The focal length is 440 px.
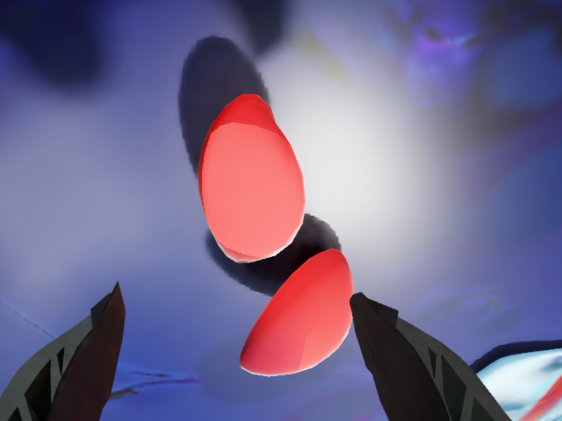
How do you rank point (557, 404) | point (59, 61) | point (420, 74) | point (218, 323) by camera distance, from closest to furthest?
point (59, 61) → point (420, 74) → point (218, 323) → point (557, 404)

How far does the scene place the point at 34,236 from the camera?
0.206 m

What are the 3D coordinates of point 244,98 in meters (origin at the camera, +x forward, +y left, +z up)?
(0.150, 0.012, 0.039)

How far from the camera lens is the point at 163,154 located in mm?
191

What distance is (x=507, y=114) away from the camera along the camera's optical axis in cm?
19.9

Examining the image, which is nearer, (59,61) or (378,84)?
(59,61)

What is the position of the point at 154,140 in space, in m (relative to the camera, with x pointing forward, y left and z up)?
(0.187, 0.055, 0.031)

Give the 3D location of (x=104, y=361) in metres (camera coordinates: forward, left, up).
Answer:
(0.101, 0.044, -0.039)

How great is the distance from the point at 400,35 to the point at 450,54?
2.6 cm

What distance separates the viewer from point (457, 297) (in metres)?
0.261

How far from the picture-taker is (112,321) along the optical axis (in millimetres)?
108

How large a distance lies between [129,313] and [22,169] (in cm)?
10.3

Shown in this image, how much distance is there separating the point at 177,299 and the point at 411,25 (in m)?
0.184

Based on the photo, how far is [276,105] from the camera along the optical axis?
0.185 metres

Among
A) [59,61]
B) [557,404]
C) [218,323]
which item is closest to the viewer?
[59,61]

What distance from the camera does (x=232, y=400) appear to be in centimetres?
29.4

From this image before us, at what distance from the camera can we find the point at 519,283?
10.37 inches

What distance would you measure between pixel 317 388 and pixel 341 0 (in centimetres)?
24.7

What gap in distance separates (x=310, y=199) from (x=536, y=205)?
13.8 cm

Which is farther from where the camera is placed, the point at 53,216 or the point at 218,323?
the point at 218,323

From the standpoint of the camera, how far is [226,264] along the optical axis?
227 mm

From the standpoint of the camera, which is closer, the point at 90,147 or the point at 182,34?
the point at 182,34

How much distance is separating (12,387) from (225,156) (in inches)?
3.99
